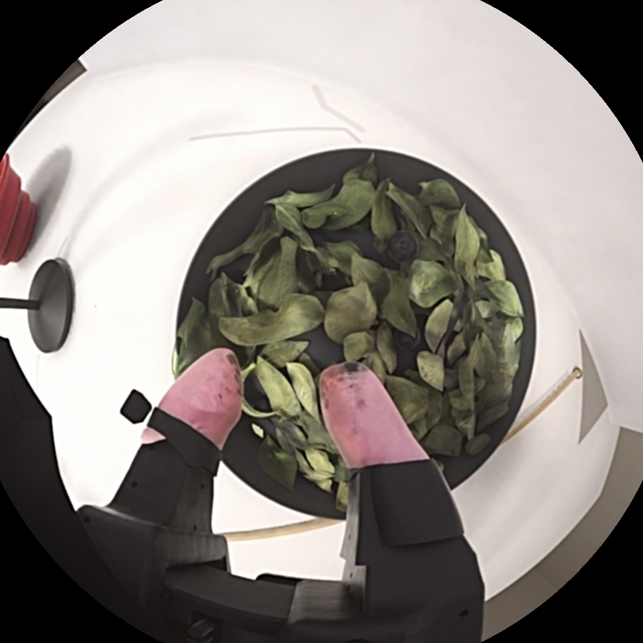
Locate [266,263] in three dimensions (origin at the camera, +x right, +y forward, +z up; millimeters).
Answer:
(-28, 122, 30)

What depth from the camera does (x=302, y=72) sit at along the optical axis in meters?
0.138

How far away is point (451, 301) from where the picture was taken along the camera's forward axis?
142mm

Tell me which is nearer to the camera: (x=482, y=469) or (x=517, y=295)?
(x=517, y=295)

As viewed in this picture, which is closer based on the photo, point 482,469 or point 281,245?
point 281,245

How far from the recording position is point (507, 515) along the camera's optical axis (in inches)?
6.49

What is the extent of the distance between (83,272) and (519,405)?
0.339m

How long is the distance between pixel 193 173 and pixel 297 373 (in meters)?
0.156

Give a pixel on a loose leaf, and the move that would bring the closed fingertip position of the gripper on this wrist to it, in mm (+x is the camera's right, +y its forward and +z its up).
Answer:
(268, 324), offset (-12, 50, 5)

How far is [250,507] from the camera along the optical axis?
14.2 centimetres

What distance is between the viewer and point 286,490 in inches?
4.64

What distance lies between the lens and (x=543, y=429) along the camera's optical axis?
0.165 m

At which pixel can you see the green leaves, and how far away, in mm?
[500,348], 145 mm

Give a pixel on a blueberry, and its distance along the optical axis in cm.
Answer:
[404, 242], 11.6 cm

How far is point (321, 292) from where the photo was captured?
0.132 m

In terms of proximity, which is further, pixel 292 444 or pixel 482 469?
pixel 482 469

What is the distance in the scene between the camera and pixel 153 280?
137 millimetres

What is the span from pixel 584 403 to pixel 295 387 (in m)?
0.363

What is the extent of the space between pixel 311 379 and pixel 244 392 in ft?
0.143

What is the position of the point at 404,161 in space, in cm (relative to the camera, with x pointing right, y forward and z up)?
(4.8, 11.7, 9.3)
